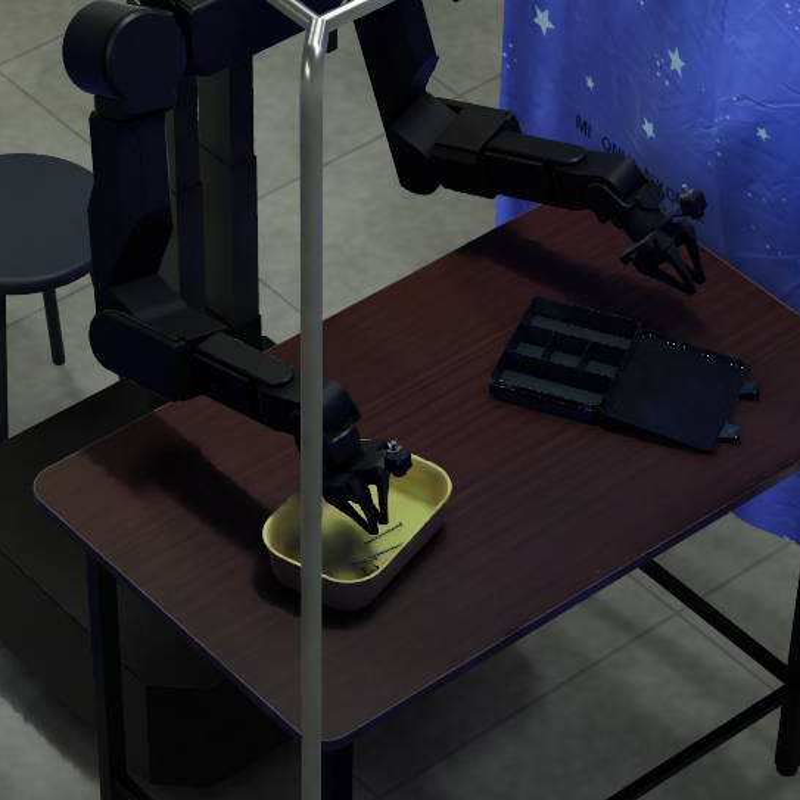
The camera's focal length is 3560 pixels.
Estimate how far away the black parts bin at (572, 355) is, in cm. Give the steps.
Actual size ~ 31.6 cm
Opposite edges: (507, 344), (734, 405)
Size in pixels = sqrt((734 - 507)**2 + (405 - 344)**2) = 235 px
Depth = focal length * actual size / size in pixels = 3560 * 31.6 / 235 = 478.7 cm
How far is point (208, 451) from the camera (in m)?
4.640
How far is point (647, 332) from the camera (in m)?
4.779
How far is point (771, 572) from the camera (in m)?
5.536
